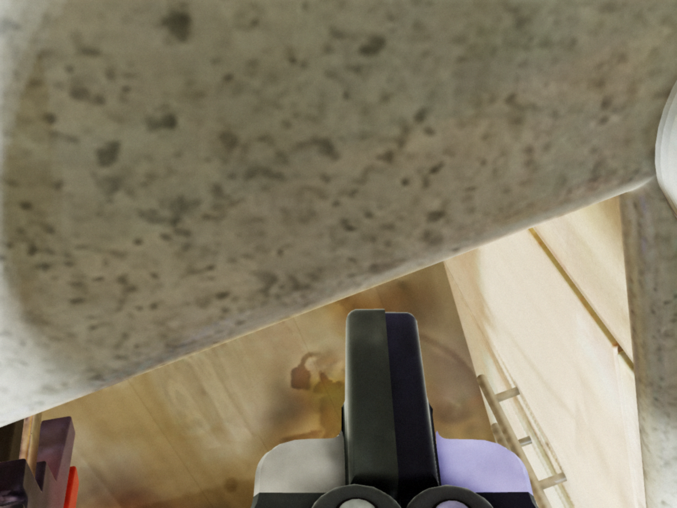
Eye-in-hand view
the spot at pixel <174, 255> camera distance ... 24.9cm
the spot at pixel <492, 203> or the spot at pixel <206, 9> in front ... the spot at pixel <206, 9>
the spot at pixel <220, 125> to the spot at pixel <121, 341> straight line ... 8.3cm
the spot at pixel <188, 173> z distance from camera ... 23.4cm
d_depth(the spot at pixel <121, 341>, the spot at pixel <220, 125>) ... 3.5cm
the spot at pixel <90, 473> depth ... 149.7cm
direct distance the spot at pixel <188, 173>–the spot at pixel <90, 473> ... 139.7cm
